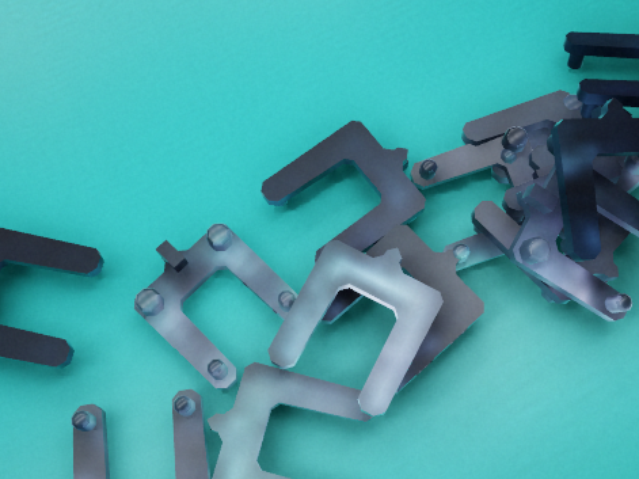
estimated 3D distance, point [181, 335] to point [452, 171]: 58 mm
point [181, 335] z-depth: 143 mm
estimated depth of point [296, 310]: 133 mm
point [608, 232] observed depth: 142 mm
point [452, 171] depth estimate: 148 mm
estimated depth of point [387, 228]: 144 mm
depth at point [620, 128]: 130 mm
